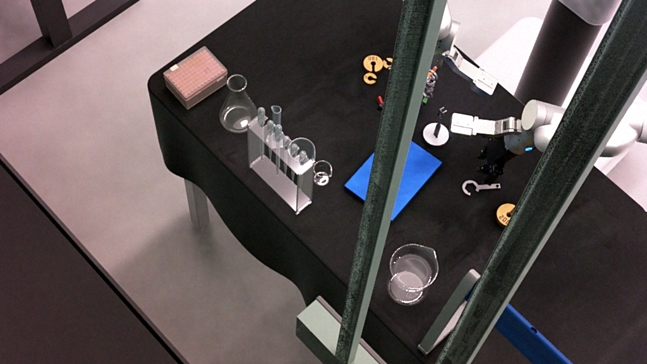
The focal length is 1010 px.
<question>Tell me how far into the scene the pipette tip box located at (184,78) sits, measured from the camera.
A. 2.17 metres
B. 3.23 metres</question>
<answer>A</answer>
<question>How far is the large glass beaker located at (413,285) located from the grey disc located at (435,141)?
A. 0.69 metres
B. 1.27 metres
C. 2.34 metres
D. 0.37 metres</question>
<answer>D</answer>
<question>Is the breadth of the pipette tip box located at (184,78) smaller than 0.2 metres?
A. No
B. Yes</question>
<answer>B</answer>
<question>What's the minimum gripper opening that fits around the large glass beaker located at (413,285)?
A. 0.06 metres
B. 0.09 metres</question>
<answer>B</answer>
